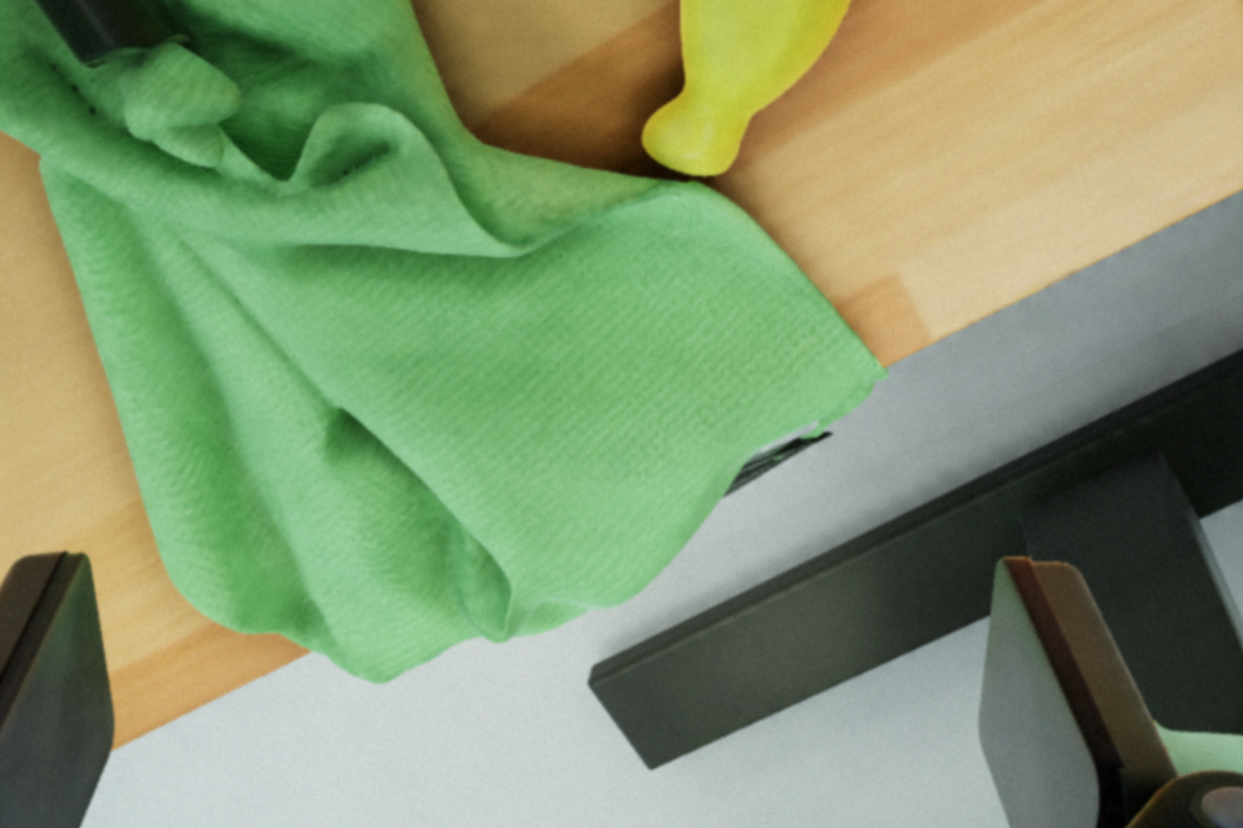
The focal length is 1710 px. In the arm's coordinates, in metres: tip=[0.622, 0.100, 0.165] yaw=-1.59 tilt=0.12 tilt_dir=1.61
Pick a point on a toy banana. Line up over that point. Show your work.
Toy banana: at (726, 39)
Where the gripper would land: (651, 216)
Error right in the image ≈ 0.011 m
Error up in the image ≈ 0.033 m
Image right, in the arm's axes = (cos(yaw), sin(yaw)) = (cos(-1.59), sin(-1.59)) = (-0.019, -1.000)
Image up, in the arm's axes = (-sin(yaw), cos(yaw)) = (1.000, -0.019)
Move = error right × image right + error up × image up = 0.011 × (-0.019, -1.000) + 0.033 × (1.000, -0.019) = (0.033, -0.012) m
Target = tip + move = (0.622, 0.100) + (0.033, -0.012) = (0.655, 0.088) m
Distance to move = √(0.033² + (-0.012)²) = 0.035 m
Lined up already (within 0.02 m)? 0.035 ≥ 0.02, so no
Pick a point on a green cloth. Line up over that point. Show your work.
Green cloth: at (320, 395)
Where the gripper would land: (651, 216)
Error right in the image ≈ -0.056 m
Error up in the image ≈ -0.031 m
Image right, in the arm's axes = (cos(yaw), sin(yaw)) = (cos(-1.59), sin(-1.59)) = (-0.019, -1.000)
Image up, in the arm's axes = (-sin(yaw), cos(yaw)) = (1.000, -0.019)
Move = error right × image right + error up × image up = -0.056 × (-0.019, -1.000) + (-0.031) × (1.000, -0.019) = (-0.030, 0.057) m
Target = tip + move = (0.622, 0.100) + (-0.030, 0.057) = (0.592, 0.157) m
Distance to move = √((-0.030)² + 0.057²) = 0.064 m
Lined up already (within 0.02 m)? 0.064 ≥ 0.02, so no
